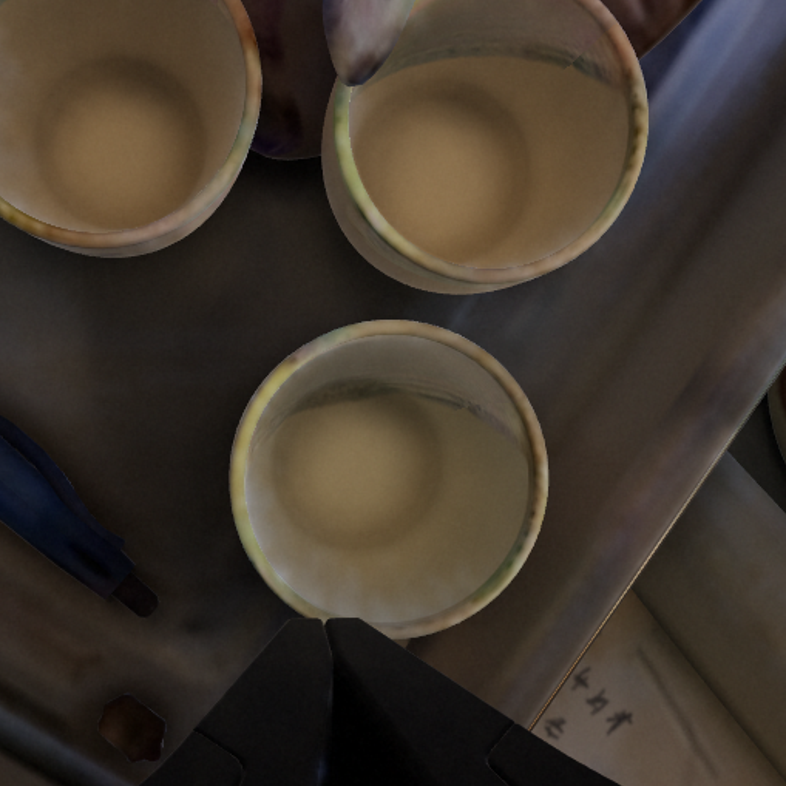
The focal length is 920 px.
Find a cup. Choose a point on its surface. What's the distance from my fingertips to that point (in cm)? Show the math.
Where the fingertips would meet: pixel (320, 661), depth ≈ 11.0 cm
Cup: pixel (337, 454), depth ≈ 21.1 cm
Ahead = object depth - fingertip depth = 21.1 - 11.0 = 10.1 cm
Right of the fingertips ≈ 0.9 cm
Down from the fingertips ≈ -2.5 cm
Distance = √(ahead² + right² + down²) = √(10.1² + 0.9² + (-2.5)²) = 10.4 cm
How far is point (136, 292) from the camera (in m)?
0.211
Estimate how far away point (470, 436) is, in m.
0.197
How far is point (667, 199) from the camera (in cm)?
21.7
